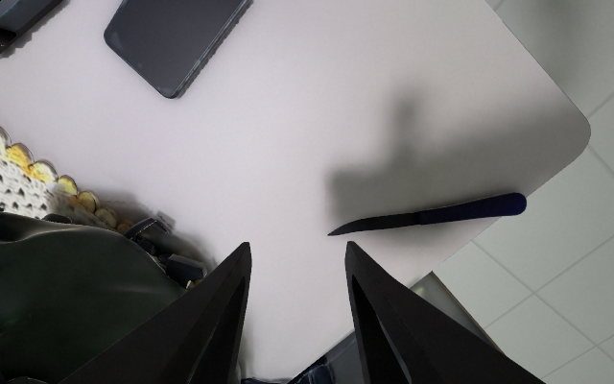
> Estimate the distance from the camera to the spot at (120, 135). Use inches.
Around 9.6 inches.
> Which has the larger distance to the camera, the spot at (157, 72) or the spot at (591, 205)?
The spot at (591, 205), it's more distant.
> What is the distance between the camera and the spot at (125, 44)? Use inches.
About 8.2 inches.
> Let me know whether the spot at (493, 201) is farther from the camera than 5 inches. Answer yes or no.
yes
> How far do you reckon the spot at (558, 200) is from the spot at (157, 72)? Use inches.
61.4 inches or so.
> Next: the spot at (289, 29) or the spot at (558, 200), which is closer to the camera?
The spot at (289, 29) is closer.
